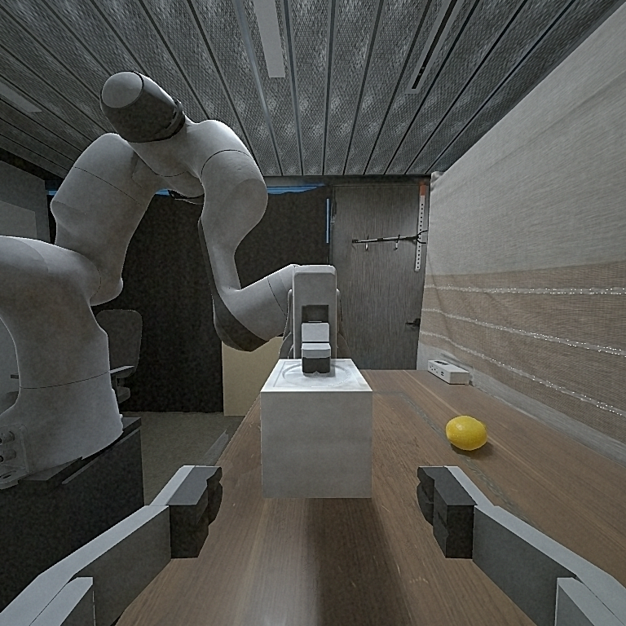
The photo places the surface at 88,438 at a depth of 14.5 in.
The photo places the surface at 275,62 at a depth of 40.2 in.
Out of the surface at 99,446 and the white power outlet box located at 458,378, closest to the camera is the surface at 99,446.
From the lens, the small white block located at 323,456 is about 3.7 in away.
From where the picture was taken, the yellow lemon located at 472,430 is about 14.9 in away.
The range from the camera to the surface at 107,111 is 11.8 in.
